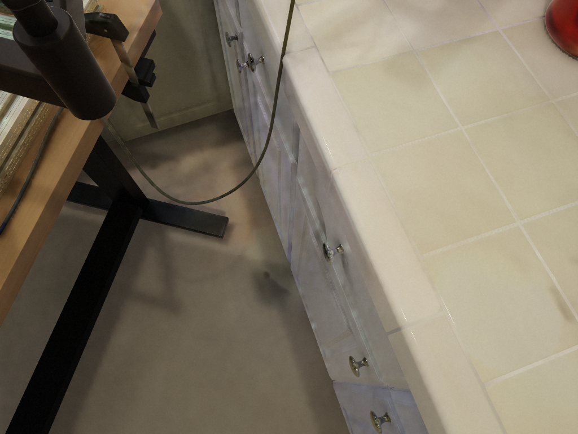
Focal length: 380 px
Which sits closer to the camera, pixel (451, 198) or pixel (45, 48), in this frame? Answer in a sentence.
Between pixel (451, 198) and pixel (45, 48), the lens is nearest to pixel (45, 48).
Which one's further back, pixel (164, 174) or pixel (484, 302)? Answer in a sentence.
In terms of distance to the camera, between pixel (164, 174) and pixel (484, 302) the larger belongs to pixel (164, 174).
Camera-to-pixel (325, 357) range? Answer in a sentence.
From the viewpoint of this photo, pixel (325, 357) is 101.6 centimetres away.
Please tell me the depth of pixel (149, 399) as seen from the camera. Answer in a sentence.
From where the picture was taken, pixel (149, 399) is about 112.1 centimetres away.
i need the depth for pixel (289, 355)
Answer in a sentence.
Pixel (289, 355) sits 117.3 centimetres from the camera.
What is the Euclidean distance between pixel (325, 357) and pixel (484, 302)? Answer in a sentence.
The segment joining pixel (325, 357) and pixel (484, 302) has a length of 75.1 centimetres.
